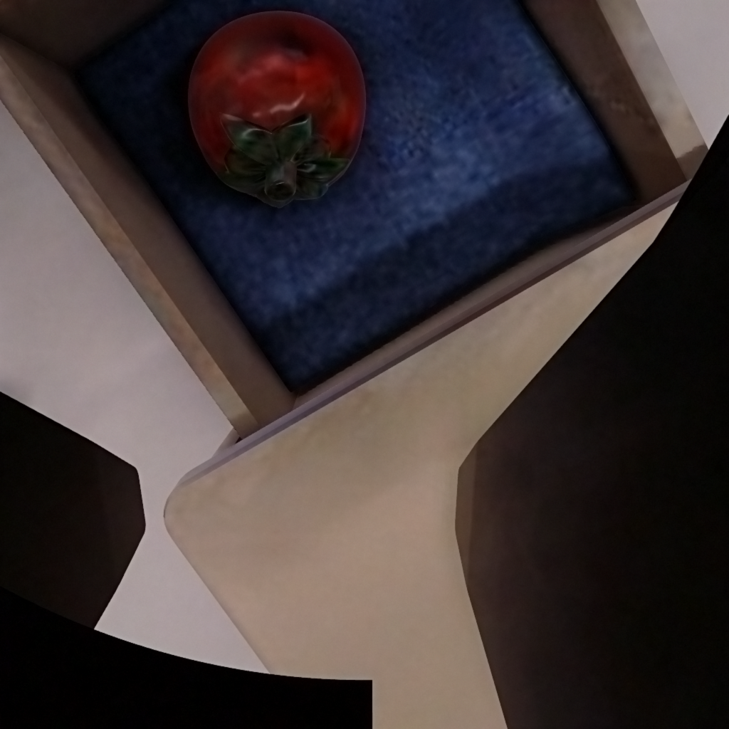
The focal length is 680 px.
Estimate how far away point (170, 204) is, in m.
0.180
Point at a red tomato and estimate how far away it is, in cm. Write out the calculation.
Pixel: (273, 92)
Edges: (193, 130), (364, 85)
Size in pixels = √((364 − 193)² + (130 − 85)²) = 177 px
Physical size ≈ 3.9 cm
Distance from the camera = focal length × physical size / size in pixels = 680 × 3.9 / 177 = 15.0 cm
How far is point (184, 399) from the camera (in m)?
0.235
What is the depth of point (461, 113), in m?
0.175
